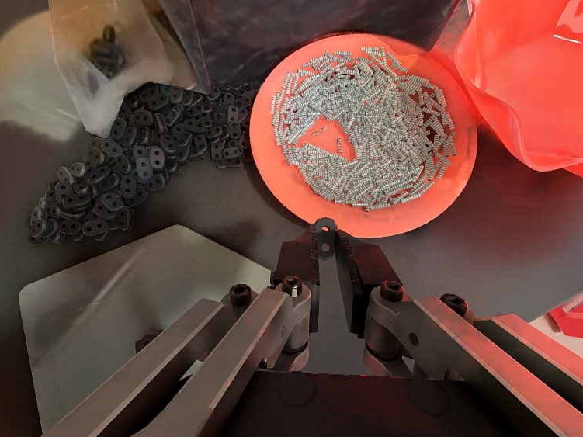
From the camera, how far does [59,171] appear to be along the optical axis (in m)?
0.247

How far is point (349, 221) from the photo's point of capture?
0.212m

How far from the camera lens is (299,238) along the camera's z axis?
0.341ft

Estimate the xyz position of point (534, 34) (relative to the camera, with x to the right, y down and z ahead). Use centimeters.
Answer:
(23.6, -17.9, 24.2)

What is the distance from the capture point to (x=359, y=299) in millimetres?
73

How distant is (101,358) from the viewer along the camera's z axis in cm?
22.2

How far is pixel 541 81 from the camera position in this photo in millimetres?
240

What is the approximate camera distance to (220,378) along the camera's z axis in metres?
0.035

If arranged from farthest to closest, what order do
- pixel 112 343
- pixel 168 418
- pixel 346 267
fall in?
1. pixel 112 343
2. pixel 346 267
3. pixel 168 418

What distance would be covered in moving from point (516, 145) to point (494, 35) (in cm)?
14.2

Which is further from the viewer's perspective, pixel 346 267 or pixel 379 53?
pixel 379 53

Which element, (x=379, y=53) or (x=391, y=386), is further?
(x=379, y=53)

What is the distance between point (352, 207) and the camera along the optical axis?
227mm

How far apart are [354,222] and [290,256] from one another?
0.137 metres

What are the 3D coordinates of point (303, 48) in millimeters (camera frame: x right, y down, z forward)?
(12, -164, 239)

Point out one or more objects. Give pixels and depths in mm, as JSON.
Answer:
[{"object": "orange dish", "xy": [268, 150], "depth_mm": 229}]

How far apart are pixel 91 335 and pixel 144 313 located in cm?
5.1

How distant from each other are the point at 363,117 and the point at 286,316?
0.229 m
